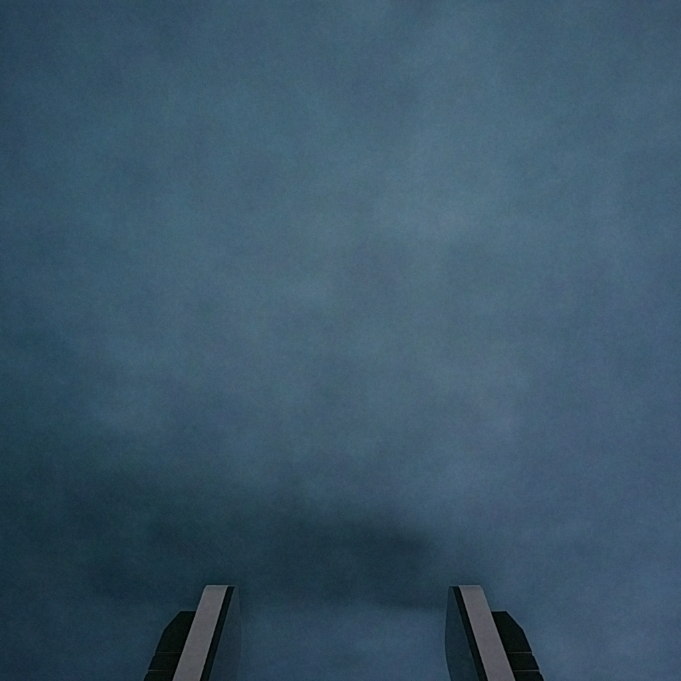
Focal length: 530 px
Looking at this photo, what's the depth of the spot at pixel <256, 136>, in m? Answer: Around 0.103 meters
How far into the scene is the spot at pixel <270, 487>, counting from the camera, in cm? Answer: Around 12.7 centimeters
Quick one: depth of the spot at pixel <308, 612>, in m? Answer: Around 0.139 meters
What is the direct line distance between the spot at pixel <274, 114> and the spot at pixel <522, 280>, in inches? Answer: Around 2.4 inches
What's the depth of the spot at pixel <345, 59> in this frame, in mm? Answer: Around 99 millimeters
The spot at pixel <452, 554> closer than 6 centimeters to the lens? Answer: No
